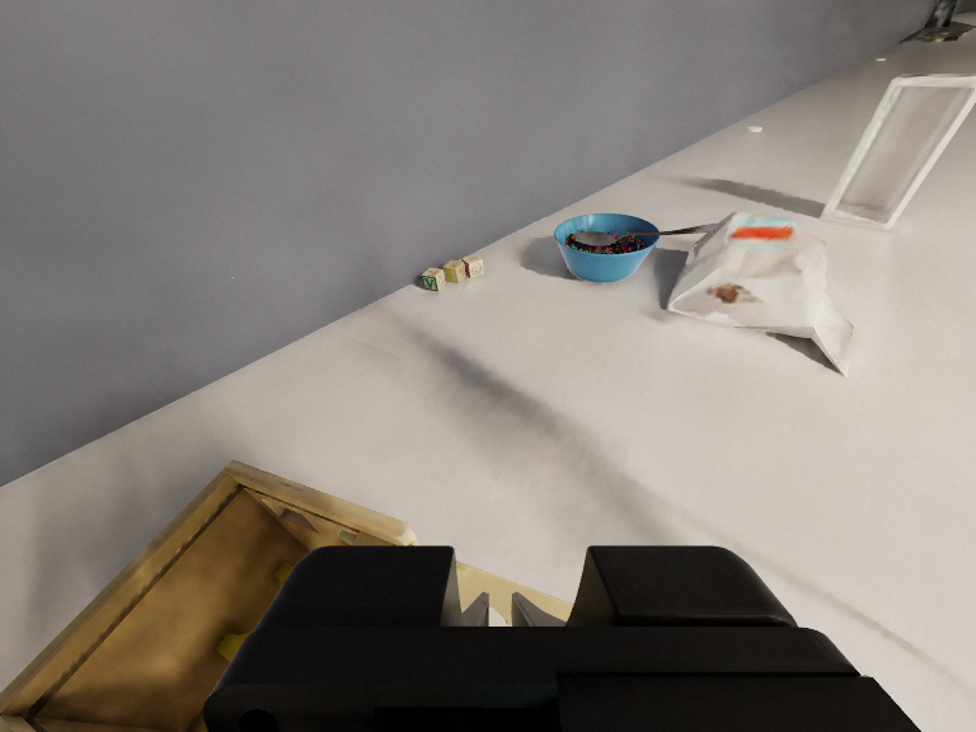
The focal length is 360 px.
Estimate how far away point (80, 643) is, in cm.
17.8
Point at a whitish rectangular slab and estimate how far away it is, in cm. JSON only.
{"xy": [868, 198], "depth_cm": 72.6}
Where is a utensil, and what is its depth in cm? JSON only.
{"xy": [587, 240], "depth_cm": 66.3}
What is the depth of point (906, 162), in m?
0.67
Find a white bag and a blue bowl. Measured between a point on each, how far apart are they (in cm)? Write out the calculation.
White bag: pixel (727, 285), depth ~ 51.4 cm
Blue bowl: pixel (576, 259), depth ~ 60.6 cm
Offset across the image ~ 20.2 cm
Depth offset = 60.6 - 51.4 = 9.2 cm
Total distance = sqrt(offset across the image**2 + depth offset**2) = sqrt(20.2**2 + 9.2**2) = 22.2 cm
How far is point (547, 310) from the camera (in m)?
0.59
